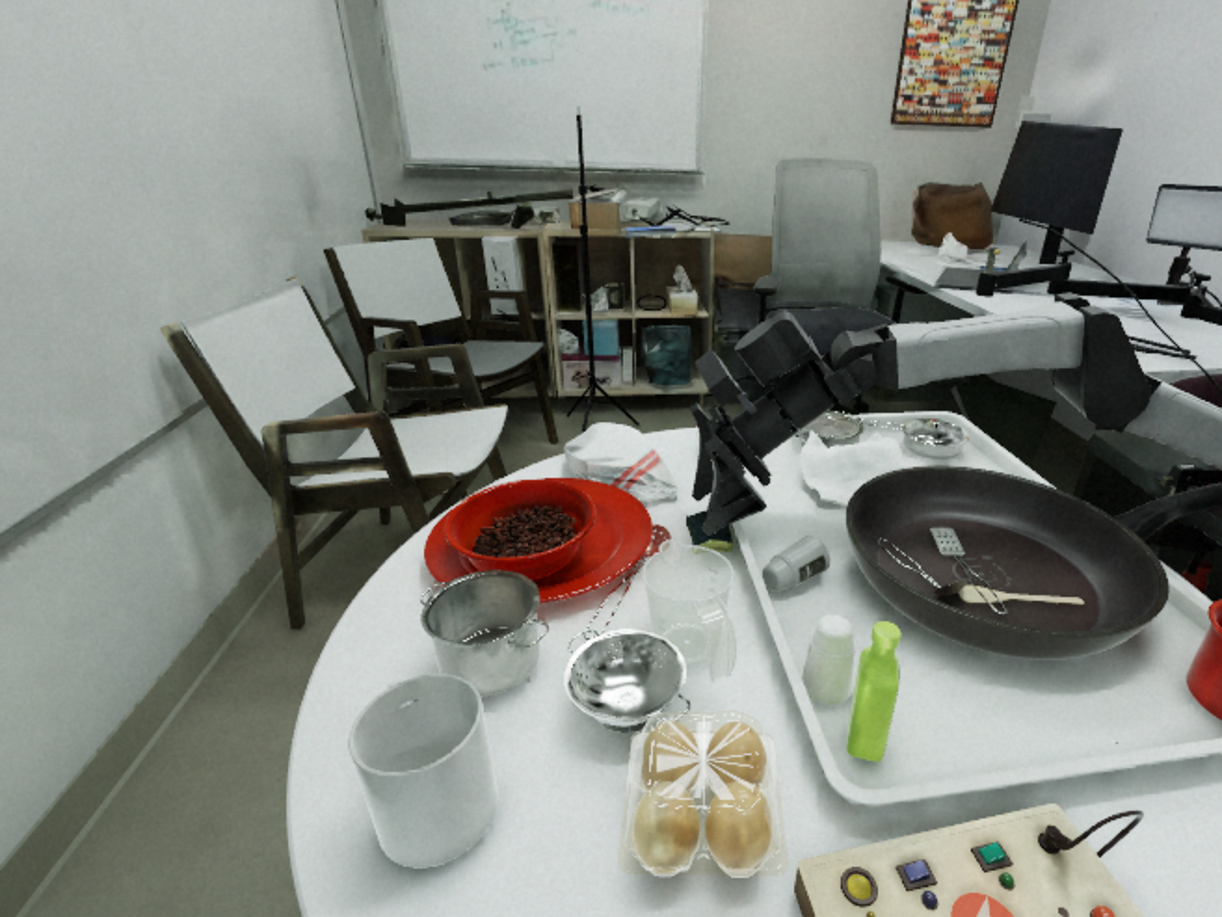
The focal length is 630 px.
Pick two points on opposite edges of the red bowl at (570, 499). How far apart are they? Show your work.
Real size ≈ 15.6 cm
Edges: (444, 530), (589, 530)
Size in the image = 589 − 444 = 145 px
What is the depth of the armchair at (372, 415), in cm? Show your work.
Real size ≈ 59.5 cm
Edges: (249, 470), (473, 372)
Size in the image = √((473 − 249)² + (470 − 372)²) = 244 px
Depth = focal length × real size ÷ size in the image = 630 × 59.5 ÷ 244 = 153.6 cm
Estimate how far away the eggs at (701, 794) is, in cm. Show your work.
Real size ≈ 10.8 cm
Edges: (624, 794), (780, 794)
Size in the image = 780 − 624 = 156 px
Depth = focal length × real size ÷ size in the image = 630 × 10.8 ÷ 156 = 43.6 cm
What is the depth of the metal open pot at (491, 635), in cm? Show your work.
Real size ≈ 11.2 cm
Edges: (470, 575), (505, 691)
Size in the image = √((505 − 470)² + (691 − 575)²) = 121 px
Depth = focal length × real size ÷ size in the image = 630 × 11.2 ÷ 121 = 58.3 cm
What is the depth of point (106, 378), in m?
1.230
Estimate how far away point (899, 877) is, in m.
0.399
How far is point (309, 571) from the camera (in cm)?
185.1
